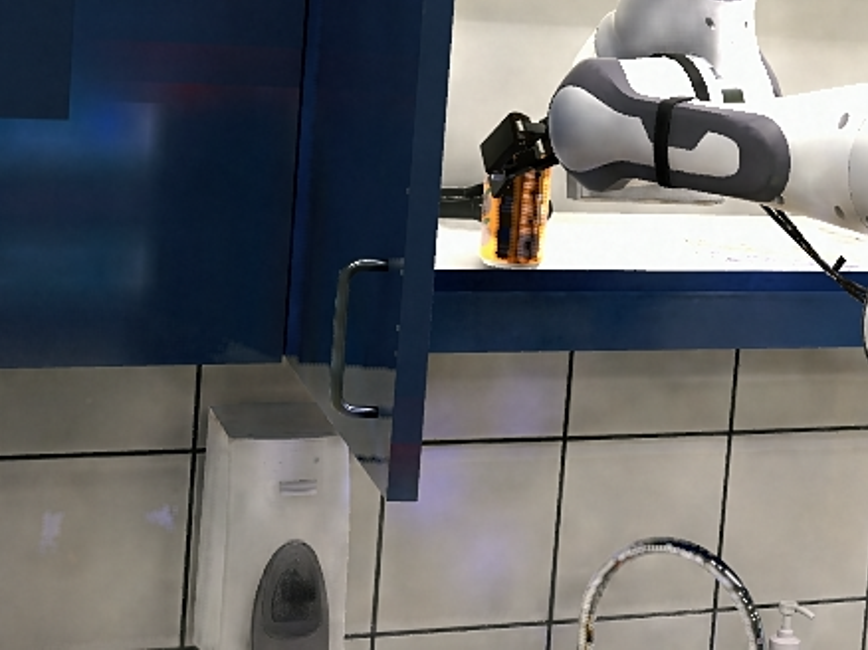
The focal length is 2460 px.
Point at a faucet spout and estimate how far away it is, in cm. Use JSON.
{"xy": [643, 547], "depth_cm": 250.3}
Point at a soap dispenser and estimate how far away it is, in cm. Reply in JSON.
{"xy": [278, 625], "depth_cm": 235.2}
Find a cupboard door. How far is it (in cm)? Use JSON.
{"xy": [353, 125], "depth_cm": 180.4}
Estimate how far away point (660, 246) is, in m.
2.365
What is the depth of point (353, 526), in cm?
249.5
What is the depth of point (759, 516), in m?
2.728
